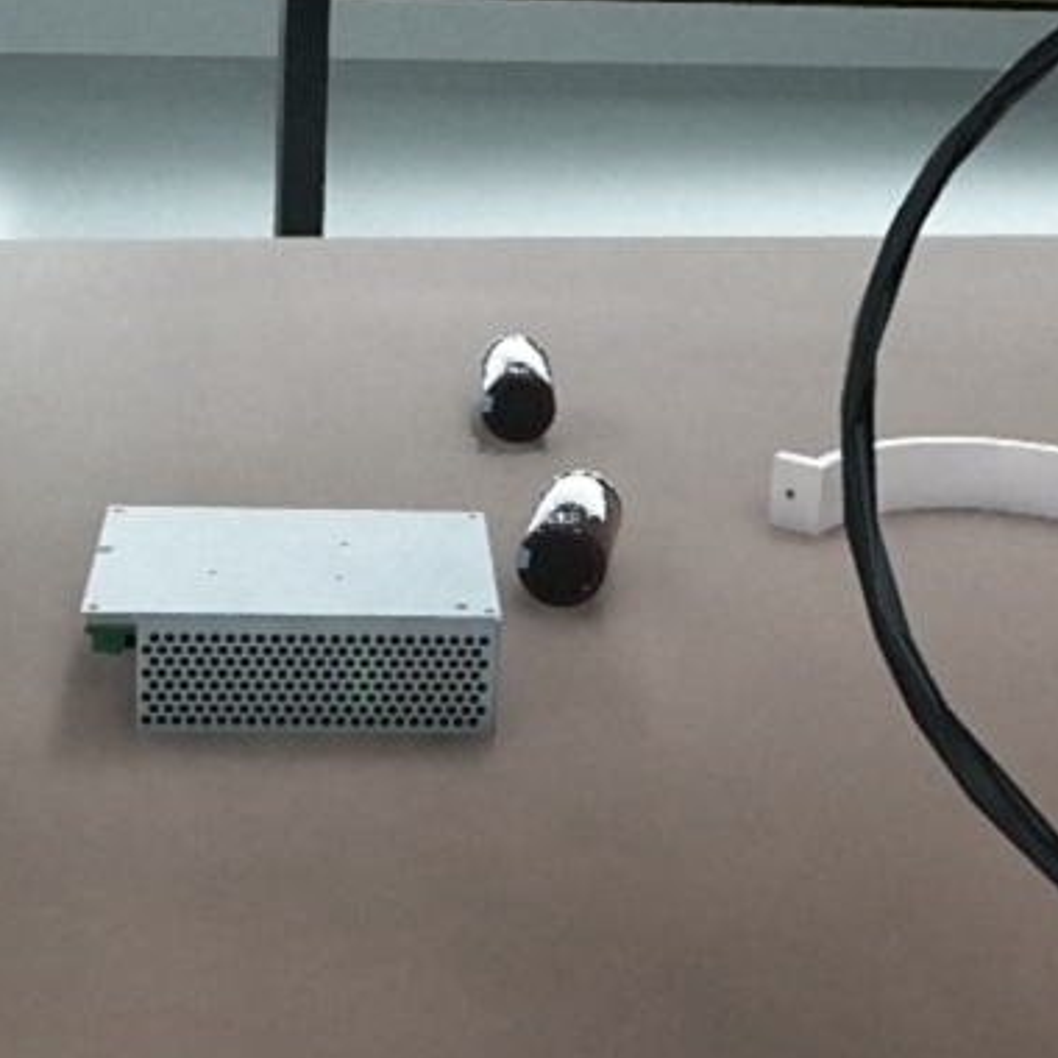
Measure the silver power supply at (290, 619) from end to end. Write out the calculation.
Actual span: about 12.7 cm
Edge pixels: (86, 618), (501, 621)
Span in the image = sqrt((501 - 86)^2 + (621 - 618)^2) = 415 px
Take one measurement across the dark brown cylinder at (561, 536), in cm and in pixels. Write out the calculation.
Actual span: about 3.1 cm
Edge pixels: (529, 525), (611, 553)
Span in the image = sqrt((611 - 529)^2 + (553 - 525)^2) = 87 px
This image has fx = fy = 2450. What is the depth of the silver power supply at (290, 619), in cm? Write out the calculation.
Depth = focal length * actual span / span in the image = 2450 * 12.7 / 415 = 75.0 cm
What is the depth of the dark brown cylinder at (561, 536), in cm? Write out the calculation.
Depth = focal length * actual span / span in the image = 2450 * 3.1 / 87 = 87.3 cm
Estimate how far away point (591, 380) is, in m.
1.164
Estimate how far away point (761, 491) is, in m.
1.020
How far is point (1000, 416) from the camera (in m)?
1.147
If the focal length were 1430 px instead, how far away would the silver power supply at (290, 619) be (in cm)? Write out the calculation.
Depth = focal length * actual span / span in the image = 1430 * 12.7 / 415 = 43.8 cm
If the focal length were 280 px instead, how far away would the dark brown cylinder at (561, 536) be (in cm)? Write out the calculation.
Depth = focal length * actual span / span in the image = 280 * 3.1 / 87 = 10.0 cm
